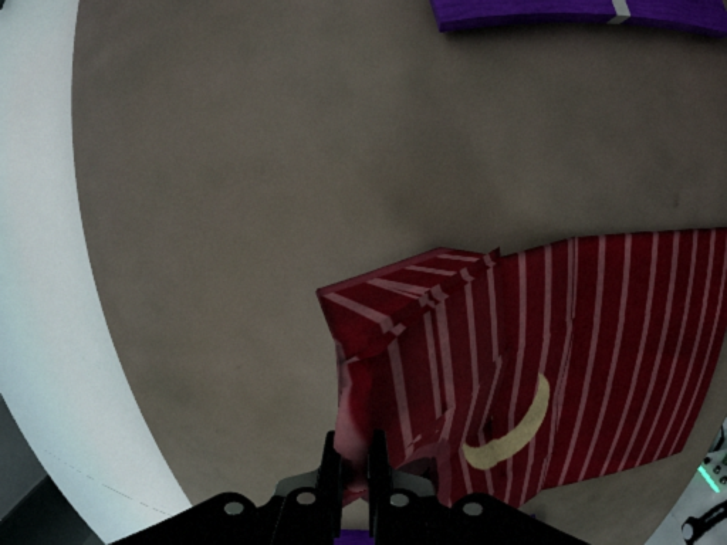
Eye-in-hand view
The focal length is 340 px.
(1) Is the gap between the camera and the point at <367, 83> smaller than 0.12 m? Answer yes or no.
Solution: No.
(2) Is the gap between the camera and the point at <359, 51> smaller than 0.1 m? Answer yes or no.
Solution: No.
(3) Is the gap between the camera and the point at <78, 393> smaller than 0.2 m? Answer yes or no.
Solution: No.
